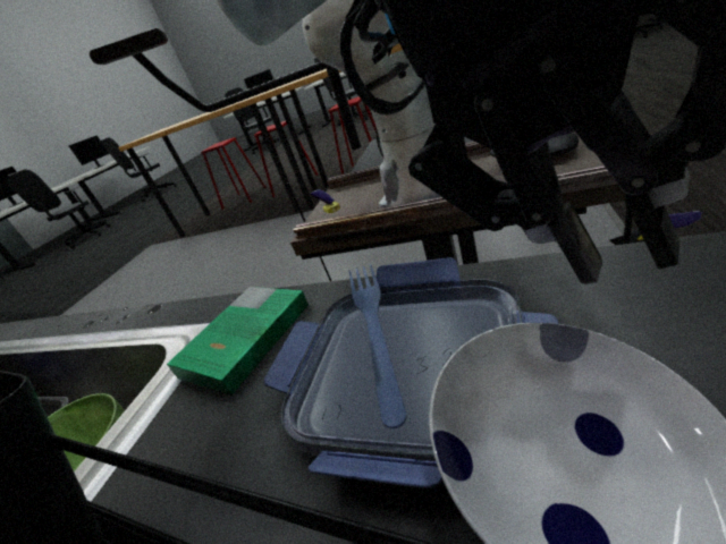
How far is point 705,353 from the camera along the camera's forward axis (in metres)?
0.24

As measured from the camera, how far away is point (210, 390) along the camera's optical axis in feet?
1.12

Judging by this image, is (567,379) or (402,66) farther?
(402,66)

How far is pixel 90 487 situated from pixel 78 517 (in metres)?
0.16

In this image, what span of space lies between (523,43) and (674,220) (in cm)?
73.7

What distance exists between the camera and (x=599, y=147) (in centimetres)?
14.7

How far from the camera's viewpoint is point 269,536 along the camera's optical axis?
0.715 feet

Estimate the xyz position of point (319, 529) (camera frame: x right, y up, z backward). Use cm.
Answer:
(-1.2, -7.0, -10.0)

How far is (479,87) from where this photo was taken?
16.1cm

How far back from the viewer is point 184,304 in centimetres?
51.0

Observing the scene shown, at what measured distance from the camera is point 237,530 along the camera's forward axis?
0.741ft

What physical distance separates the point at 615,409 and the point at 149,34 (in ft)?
3.55

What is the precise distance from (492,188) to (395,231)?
0.51m

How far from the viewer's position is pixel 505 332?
0.766ft

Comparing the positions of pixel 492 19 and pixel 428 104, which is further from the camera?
pixel 428 104

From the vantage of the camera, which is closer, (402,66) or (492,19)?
(492,19)

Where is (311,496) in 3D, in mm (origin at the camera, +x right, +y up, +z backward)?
(-33, -140, -231)
